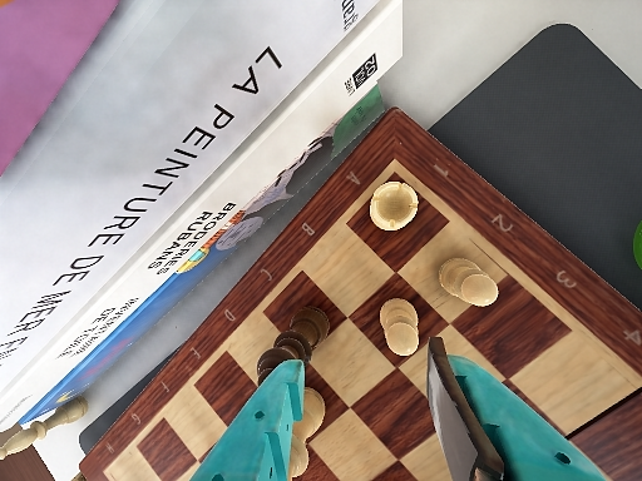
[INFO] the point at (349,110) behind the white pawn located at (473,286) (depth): 0.029 meters
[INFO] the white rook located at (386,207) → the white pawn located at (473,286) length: 0.037 meters
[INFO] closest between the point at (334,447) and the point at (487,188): the point at (487,188)
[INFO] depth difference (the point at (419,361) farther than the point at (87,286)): 0.021 meters
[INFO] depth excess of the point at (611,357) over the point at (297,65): 0.027 meters
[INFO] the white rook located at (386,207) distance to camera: 0.081 meters
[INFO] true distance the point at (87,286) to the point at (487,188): 0.155 meters
